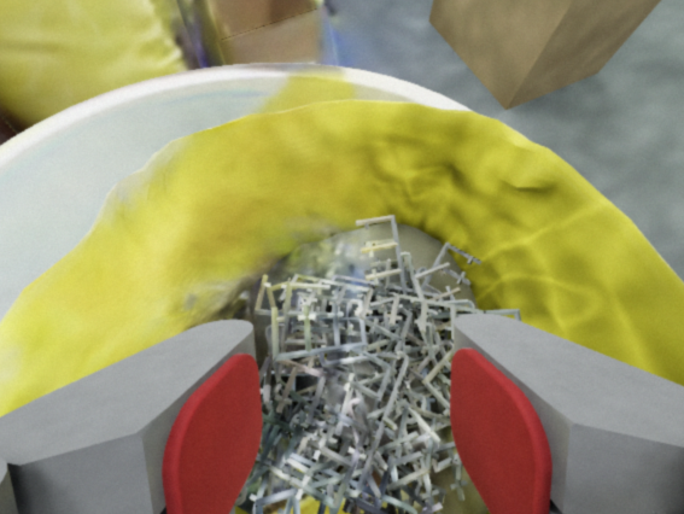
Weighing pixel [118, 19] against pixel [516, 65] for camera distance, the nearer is pixel [118, 19].
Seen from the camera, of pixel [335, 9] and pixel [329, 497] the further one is pixel [335, 9].
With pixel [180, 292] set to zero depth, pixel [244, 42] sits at 79.1 centimetres.
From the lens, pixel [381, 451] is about 18.7 centimetres away.
